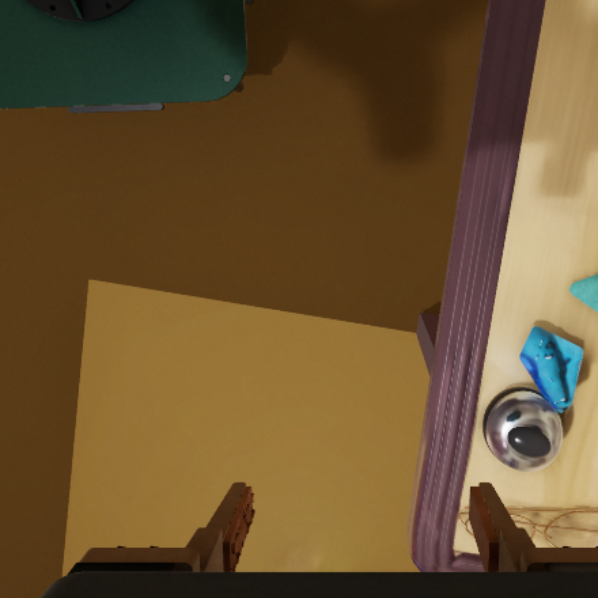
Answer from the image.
Please report the distance between the fingertips and the small blue wrapper. Tell me briefly. The small blue wrapper is 38.3 centimeters away.
I'd like the distance from the camera to pixel (x=549, y=417). Tell me briefly. Approximately 56.7 centimeters.
How far is the fingertip position from pixel (x=489, y=424)? Tell me briefly. I'd put it at 37.8 centimeters.
quick check: pixel (x=549, y=417) left or right of the tool tip
Tell me briefly. Pixel (x=549, y=417)? right.
